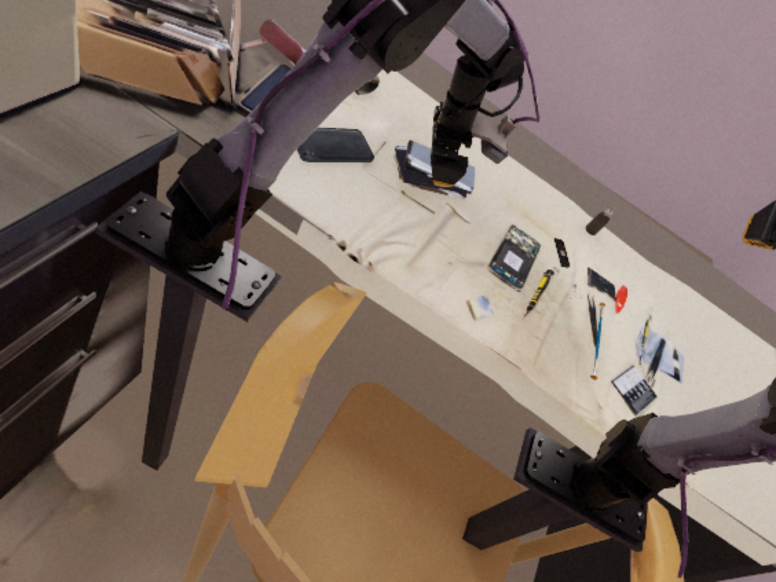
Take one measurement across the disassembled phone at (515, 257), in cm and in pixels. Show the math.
Actual size ≈ 7.4 cm
Opposite edges: (496, 248), (532, 266)
Size in the image = √((532 − 496)² + (266 − 248)²) = 40 px
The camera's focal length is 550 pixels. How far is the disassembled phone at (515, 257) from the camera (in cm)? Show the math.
Distance from the camera = focal length × actual size ÷ size in the image = 550 × 7.4 ÷ 40 = 101.8 cm
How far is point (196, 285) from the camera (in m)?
0.680
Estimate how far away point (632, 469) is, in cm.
69.3
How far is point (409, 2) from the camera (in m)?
0.545
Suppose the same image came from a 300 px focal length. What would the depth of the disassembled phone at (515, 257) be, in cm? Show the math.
Distance from the camera = focal length × actual size ÷ size in the image = 300 × 7.4 ÷ 40 = 55.5 cm
